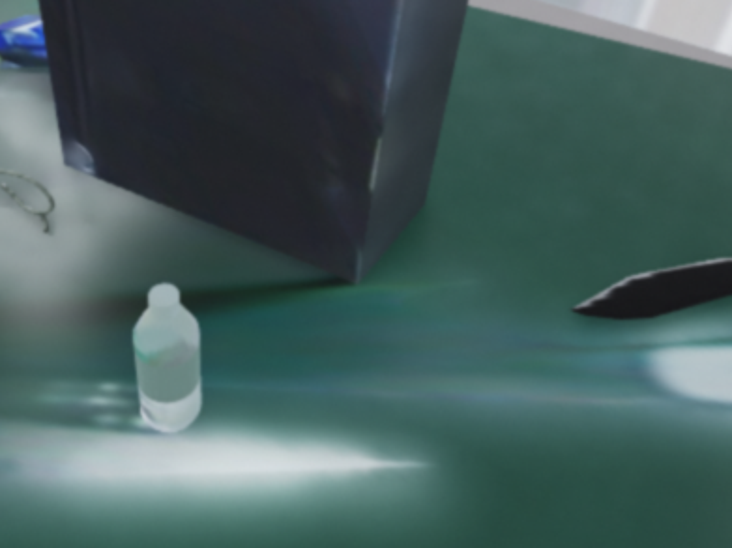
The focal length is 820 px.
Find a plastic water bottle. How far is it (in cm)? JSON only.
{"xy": [167, 348], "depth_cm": 74.8}
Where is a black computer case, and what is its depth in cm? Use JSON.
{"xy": [311, 126], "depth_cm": 90.1}
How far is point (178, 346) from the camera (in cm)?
75.2
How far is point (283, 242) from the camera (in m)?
1.029
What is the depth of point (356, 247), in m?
0.980
